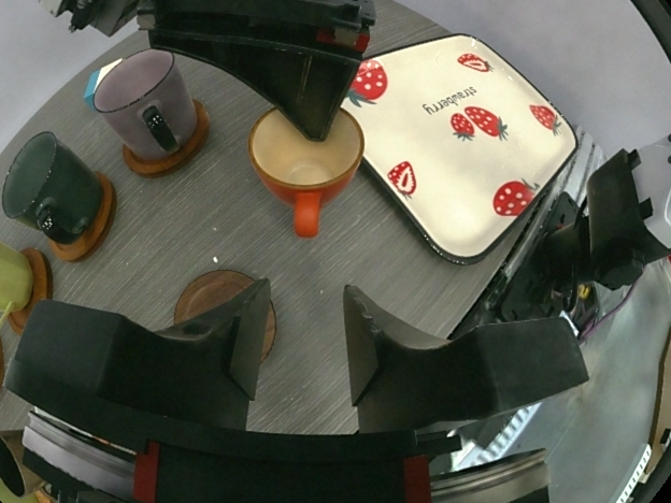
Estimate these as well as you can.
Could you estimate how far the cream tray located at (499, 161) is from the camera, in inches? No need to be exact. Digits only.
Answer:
11
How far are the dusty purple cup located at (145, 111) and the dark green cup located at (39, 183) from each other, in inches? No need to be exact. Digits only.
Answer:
7
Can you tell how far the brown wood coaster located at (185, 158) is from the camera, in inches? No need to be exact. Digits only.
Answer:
10
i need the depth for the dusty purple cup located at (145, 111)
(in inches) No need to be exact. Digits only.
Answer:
7
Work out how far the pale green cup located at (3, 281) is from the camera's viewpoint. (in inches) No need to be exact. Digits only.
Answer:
6
